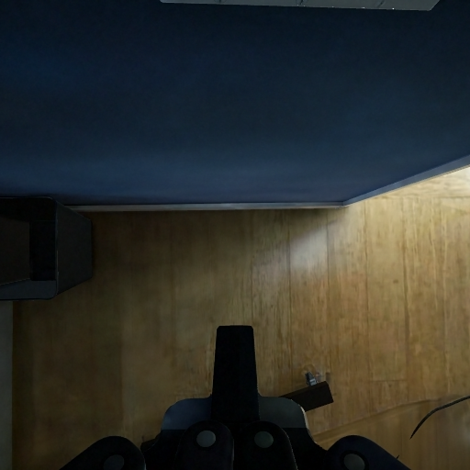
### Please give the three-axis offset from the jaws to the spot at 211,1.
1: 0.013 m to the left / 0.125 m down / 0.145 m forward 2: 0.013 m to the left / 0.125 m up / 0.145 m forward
2

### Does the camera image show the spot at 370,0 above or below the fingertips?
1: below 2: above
2

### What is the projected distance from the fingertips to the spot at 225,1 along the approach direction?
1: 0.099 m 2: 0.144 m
2

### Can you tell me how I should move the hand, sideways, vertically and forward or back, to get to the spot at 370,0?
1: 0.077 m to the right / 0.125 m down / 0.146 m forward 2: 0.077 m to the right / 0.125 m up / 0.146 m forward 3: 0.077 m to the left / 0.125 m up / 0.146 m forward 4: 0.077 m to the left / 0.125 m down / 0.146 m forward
2

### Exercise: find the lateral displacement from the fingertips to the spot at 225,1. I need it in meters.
0.005 m to the left

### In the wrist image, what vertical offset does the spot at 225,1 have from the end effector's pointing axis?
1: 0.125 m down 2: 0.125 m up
2

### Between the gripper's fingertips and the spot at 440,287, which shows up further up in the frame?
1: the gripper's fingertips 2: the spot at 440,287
2

